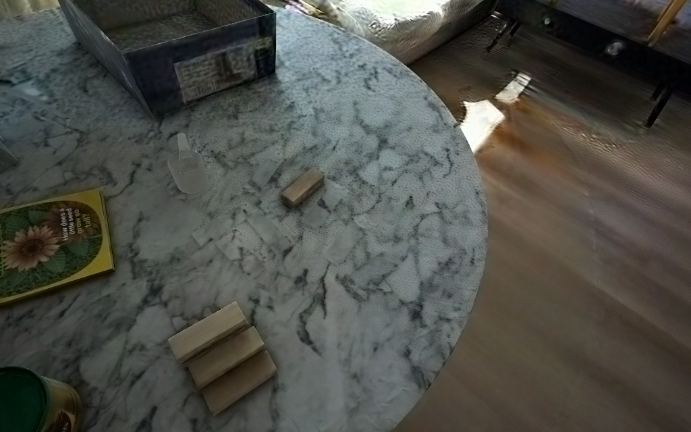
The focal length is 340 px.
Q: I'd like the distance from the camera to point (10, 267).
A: ~401 millimeters
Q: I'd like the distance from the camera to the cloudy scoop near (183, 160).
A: ~506 millimeters
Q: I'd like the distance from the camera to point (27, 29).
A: ~678 millimeters
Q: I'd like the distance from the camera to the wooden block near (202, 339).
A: ~351 millimeters
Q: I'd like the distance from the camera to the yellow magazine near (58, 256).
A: ~417 millimeters
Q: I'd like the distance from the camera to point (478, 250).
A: ~521 millimeters
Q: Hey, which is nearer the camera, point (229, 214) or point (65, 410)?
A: Point (65, 410)
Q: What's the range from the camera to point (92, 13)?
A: ~670 millimeters
